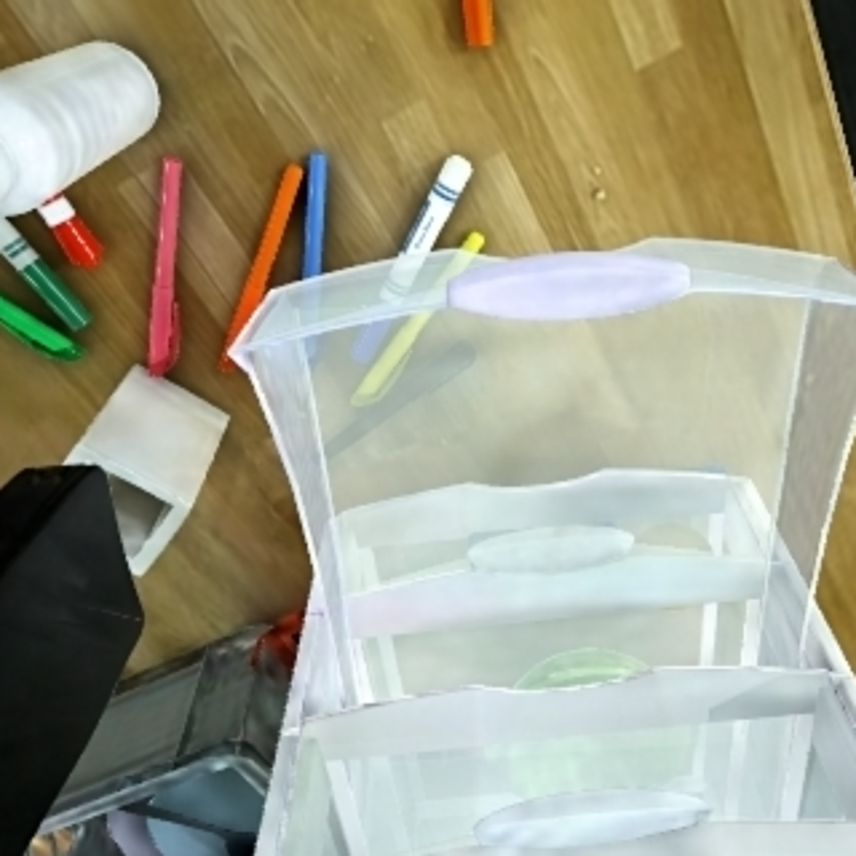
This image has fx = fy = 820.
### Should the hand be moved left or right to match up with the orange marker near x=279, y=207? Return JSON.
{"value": "left"}

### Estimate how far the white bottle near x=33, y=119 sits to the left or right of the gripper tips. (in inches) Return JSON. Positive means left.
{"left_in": 7.1}

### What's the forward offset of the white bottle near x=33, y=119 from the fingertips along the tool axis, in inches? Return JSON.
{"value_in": 9.7}

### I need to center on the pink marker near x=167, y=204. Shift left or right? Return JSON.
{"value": "left"}

